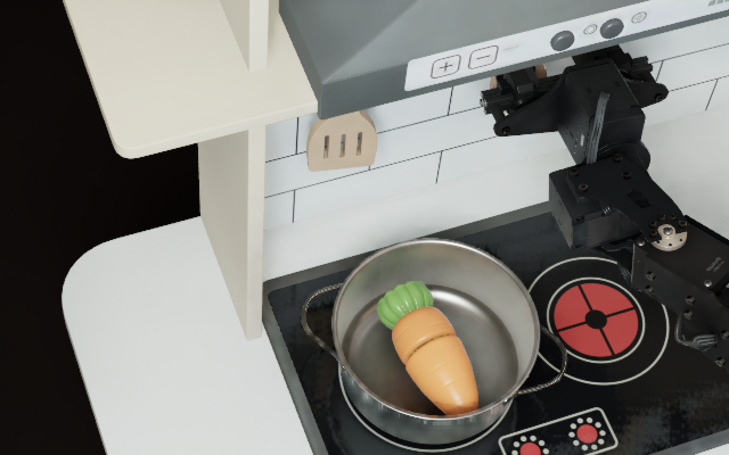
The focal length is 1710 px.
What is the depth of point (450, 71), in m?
0.815
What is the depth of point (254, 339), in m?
1.035
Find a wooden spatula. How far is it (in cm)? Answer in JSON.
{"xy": [327, 163], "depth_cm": 99.4}
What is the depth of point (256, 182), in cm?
89.3
